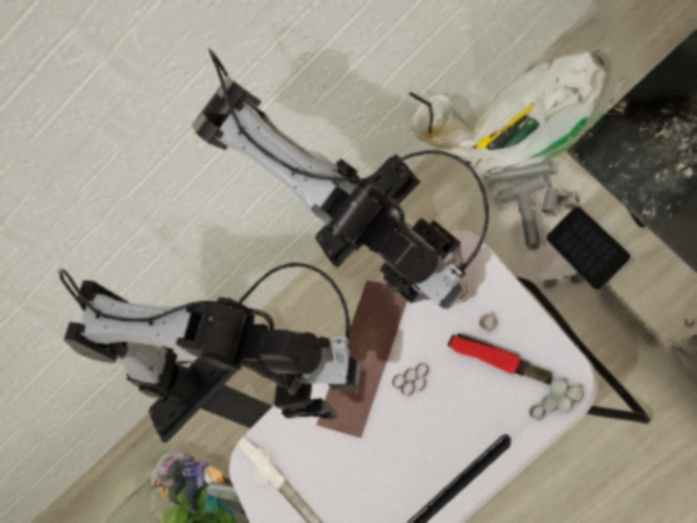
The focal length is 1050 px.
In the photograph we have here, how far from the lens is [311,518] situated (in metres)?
1.66

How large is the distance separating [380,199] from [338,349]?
21.7cm

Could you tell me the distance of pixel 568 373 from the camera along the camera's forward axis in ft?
4.87

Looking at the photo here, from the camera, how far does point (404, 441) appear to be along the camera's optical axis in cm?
160.8

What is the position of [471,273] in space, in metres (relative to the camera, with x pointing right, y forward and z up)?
(0.194, 1.655, -0.018)

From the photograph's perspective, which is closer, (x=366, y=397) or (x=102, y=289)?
(x=102, y=289)

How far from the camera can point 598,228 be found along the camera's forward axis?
1.84 metres

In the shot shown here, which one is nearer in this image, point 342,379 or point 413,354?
point 342,379

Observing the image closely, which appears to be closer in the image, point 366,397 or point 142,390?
point 366,397

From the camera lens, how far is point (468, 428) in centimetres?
154.9

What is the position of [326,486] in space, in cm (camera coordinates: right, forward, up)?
(-3.6, 166.7, -35.8)

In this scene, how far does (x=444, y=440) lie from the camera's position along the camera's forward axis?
61.66 inches

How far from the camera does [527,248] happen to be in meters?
1.90

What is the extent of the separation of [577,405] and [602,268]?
41.2 cm

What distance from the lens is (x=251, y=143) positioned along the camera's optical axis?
1447 millimetres

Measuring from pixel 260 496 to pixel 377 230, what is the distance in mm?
551

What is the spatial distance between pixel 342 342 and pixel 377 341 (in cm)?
25.4

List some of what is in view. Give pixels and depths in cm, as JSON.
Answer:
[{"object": "saw blade", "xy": [257, 454], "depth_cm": 176.7}, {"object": "clear drink cup", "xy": [452, 134], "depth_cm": 200.1}, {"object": "white plastic bag", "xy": [564, 115], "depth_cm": 193.1}]
